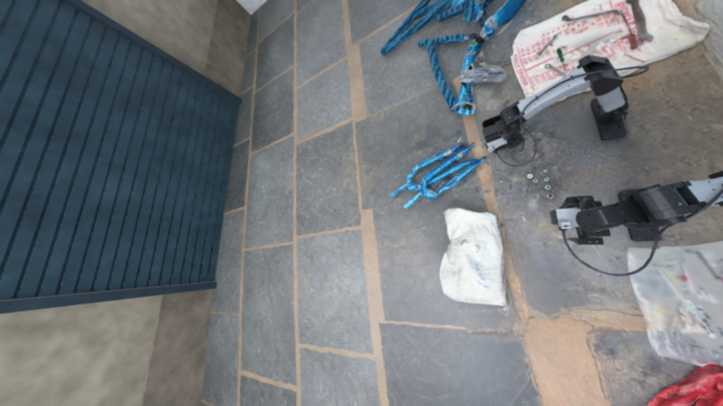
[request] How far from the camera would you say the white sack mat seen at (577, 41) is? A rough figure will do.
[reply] Approx. 107 cm.
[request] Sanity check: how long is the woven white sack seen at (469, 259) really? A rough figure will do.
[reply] Approx. 42 cm.
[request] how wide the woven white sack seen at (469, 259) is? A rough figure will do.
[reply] Approx. 27 cm.
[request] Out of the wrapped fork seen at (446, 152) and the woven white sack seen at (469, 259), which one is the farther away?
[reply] The wrapped fork.
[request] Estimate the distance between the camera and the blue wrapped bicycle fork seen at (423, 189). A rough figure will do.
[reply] Approx. 125 cm.
